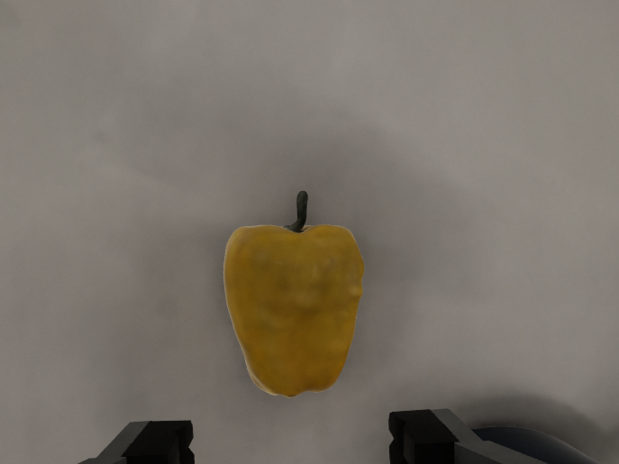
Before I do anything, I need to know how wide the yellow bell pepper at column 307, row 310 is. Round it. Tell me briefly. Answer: Probably around 7 centimeters.
